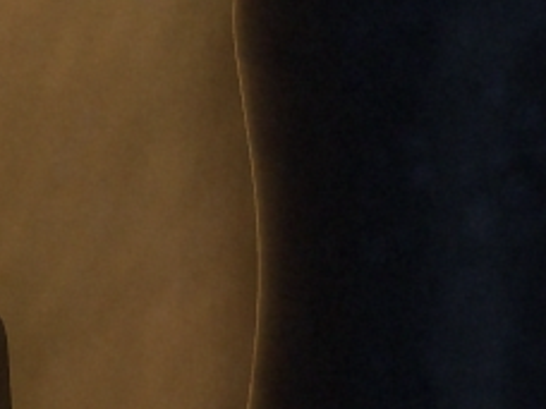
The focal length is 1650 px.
Find the depth of the spot at pixel (535, 386).
a) 8.5 cm b) 17.4 cm
=> a)
distance from camera to the spot at pixel (415, 60)?
a) 18.5 cm b) 8.1 cm c) 12.2 cm
=> b)
distance from camera to the spot at pixel (324, 314)?
a) 4.9 cm b) 8.8 cm
=> b)
Distance of the spot at pixel (298, 285) from camera < 5.3 cm?
a) No b) Yes
=> a)
